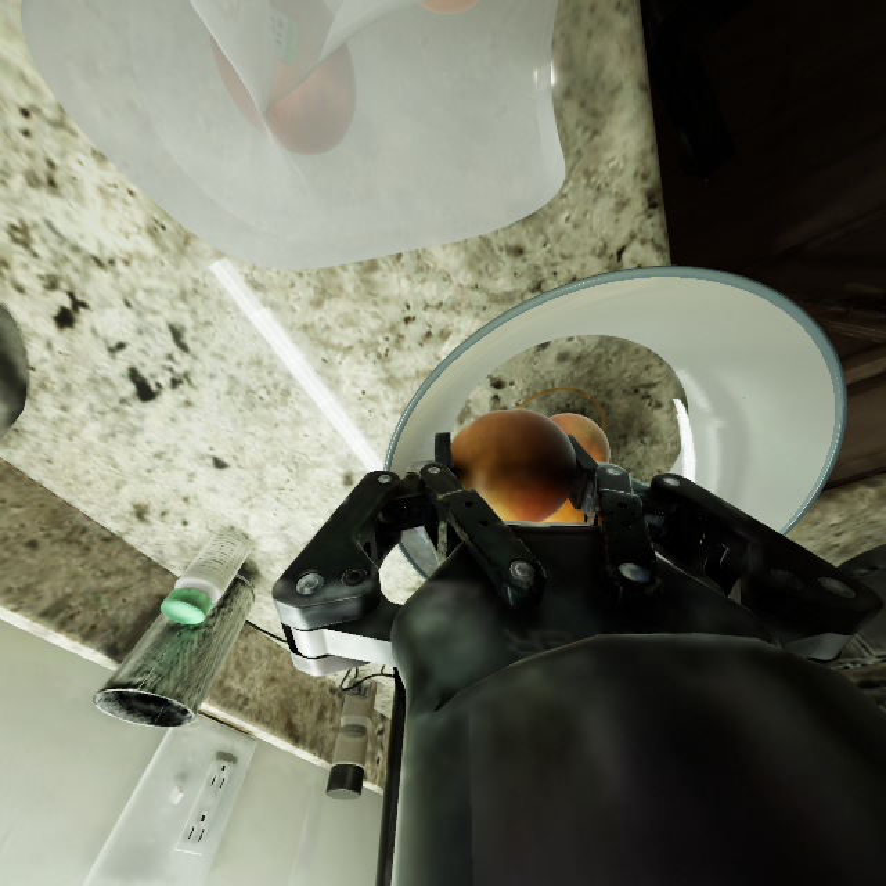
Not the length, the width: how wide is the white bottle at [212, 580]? 4.6 cm
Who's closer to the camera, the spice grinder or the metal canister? the metal canister
